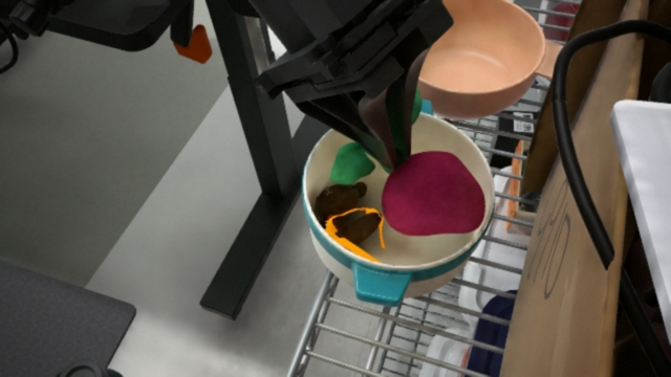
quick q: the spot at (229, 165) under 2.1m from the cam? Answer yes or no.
yes
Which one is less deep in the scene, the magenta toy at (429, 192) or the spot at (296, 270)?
magenta toy at (429, 192)
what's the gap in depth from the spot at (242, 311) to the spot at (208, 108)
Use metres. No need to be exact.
0.3
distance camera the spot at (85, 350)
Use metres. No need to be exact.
1.2
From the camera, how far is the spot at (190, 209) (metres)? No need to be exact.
1.3
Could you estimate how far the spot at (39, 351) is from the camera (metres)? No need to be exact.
1.2
